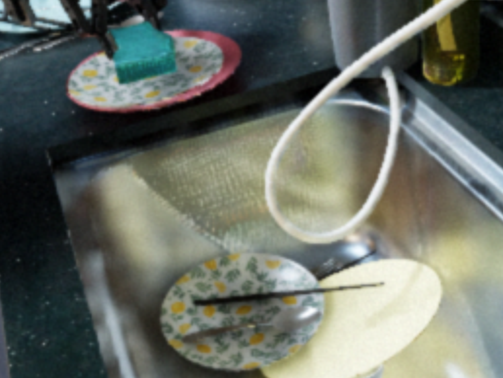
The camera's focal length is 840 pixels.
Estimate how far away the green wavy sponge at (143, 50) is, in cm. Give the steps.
Actual size ≈ 7.3 cm
Edges: (113, 58), (173, 44)
Size in pixels = sqrt((173 - 113)^2 + (58 - 44)^2) = 62 px
Distance = focal length * actual size / size in pixels = 840 * 7.3 / 62 = 98.9 cm
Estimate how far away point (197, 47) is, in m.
1.088
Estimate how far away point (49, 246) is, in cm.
81.8
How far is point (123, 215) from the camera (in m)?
1.026
